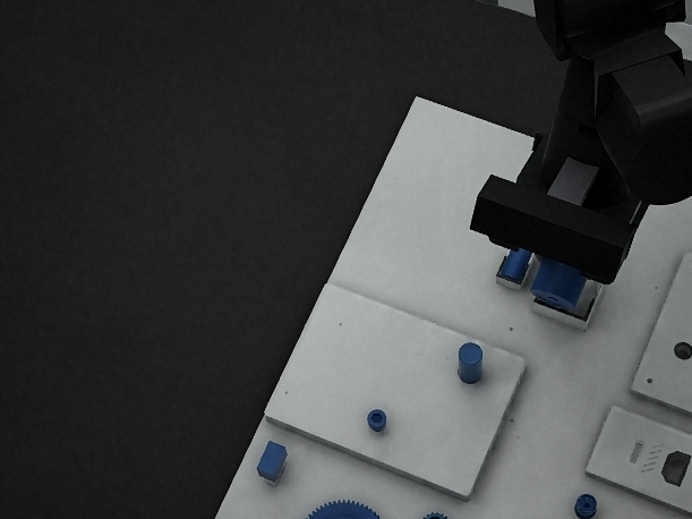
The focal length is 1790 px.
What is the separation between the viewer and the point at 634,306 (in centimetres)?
124.7

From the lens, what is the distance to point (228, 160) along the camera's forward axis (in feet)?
4.336

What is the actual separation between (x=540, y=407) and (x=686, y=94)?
308mm

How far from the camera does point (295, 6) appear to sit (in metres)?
1.371

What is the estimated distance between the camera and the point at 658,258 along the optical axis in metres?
1.261

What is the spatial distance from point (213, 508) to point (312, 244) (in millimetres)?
205

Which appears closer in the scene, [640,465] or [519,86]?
[640,465]

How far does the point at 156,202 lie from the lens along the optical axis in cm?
131.2

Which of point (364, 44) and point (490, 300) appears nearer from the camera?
point (490, 300)

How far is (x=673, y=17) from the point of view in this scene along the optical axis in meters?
1.037

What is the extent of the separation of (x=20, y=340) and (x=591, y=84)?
0.464m

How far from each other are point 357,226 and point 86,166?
20.9cm

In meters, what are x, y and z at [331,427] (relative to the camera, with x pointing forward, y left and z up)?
(1.212, 0.010, -0.114)

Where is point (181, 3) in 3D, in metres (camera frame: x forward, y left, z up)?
(1.379, 0.126, 0.196)

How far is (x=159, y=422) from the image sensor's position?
124.3 centimetres

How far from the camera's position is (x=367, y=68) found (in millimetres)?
1345

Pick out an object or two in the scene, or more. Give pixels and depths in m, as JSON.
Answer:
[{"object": "blue block", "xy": [278, 459], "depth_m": 1.192}]

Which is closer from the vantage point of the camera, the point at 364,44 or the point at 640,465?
the point at 640,465
